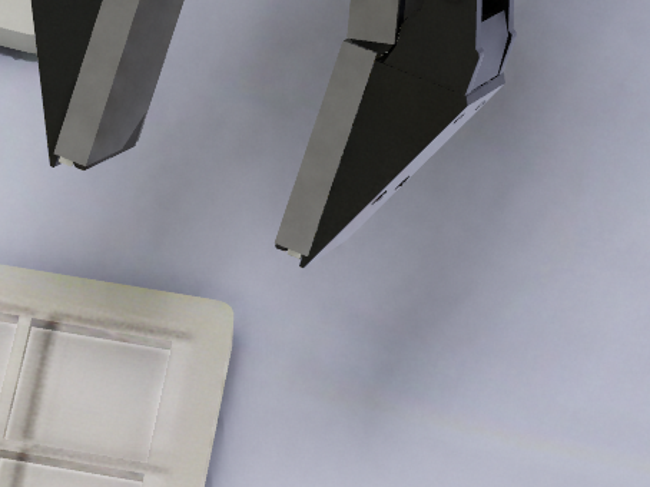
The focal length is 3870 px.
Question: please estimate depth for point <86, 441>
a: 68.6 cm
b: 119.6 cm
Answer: a

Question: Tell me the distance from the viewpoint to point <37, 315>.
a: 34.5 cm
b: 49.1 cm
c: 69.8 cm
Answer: c

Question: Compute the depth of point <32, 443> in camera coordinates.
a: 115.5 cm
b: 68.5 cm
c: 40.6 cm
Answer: b

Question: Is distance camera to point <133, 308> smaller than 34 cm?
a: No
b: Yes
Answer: a

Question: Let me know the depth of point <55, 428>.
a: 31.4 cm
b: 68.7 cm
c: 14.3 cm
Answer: b

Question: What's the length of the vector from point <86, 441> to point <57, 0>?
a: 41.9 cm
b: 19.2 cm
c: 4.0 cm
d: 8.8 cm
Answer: d

